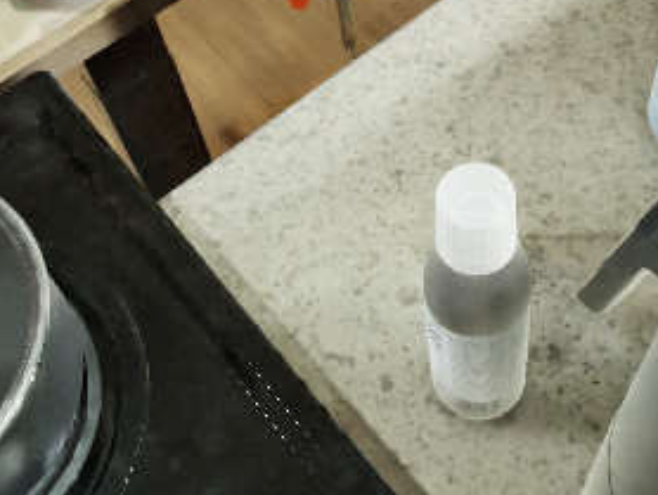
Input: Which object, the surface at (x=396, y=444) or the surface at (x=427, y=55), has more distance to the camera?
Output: The surface at (x=427, y=55)
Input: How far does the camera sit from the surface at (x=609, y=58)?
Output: 0.766 metres
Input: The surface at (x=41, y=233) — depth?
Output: 0.692 metres
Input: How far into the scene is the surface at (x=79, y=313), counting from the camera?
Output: 0.646 metres
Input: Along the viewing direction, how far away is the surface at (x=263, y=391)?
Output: 0.617 metres
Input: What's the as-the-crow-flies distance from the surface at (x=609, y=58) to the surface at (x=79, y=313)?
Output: 0.385 metres
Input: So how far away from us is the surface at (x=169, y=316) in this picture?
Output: 0.655 metres
